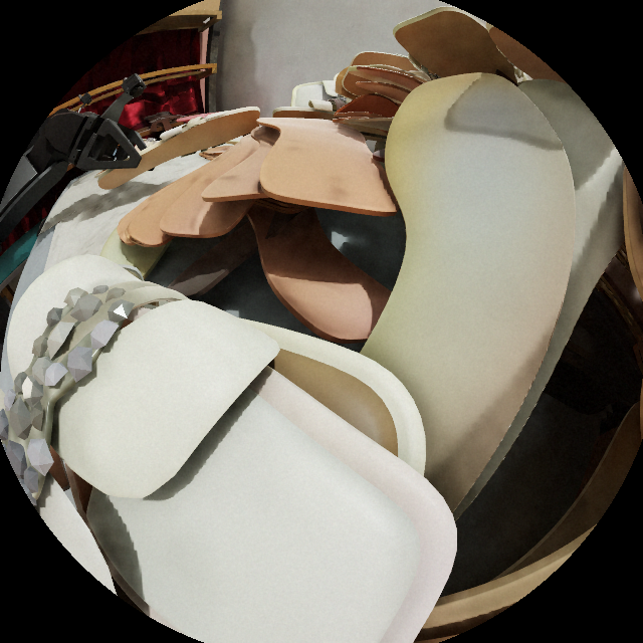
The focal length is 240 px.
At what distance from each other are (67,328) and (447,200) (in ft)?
0.347

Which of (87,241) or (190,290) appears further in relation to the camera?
(87,241)

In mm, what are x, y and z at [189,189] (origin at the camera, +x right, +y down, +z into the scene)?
(-83, -83, 116)

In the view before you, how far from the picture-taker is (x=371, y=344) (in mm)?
66

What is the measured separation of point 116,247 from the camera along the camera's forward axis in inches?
5.51

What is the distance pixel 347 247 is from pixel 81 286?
17.2 cm

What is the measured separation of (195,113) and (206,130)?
1062 mm

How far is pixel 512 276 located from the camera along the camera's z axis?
4.5cm

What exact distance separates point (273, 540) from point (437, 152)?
12.7 centimetres

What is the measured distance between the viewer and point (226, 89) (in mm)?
610

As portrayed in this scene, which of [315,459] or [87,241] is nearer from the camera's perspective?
[315,459]

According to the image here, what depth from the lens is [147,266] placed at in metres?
0.134

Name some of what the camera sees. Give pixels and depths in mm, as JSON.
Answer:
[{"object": "tan flat footwear", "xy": [194, 132], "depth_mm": 184}, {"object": "tan sole", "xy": [338, 158], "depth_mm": 99}, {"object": "pale yellow-green sole", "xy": [479, 326], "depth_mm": 49}]

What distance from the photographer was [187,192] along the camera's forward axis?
0.375 feet

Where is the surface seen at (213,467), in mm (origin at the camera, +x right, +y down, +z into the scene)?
(-19, 26, 34)

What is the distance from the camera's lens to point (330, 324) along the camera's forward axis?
76 millimetres

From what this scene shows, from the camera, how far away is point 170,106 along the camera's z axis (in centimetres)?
61.3

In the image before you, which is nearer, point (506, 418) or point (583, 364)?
point (506, 418)
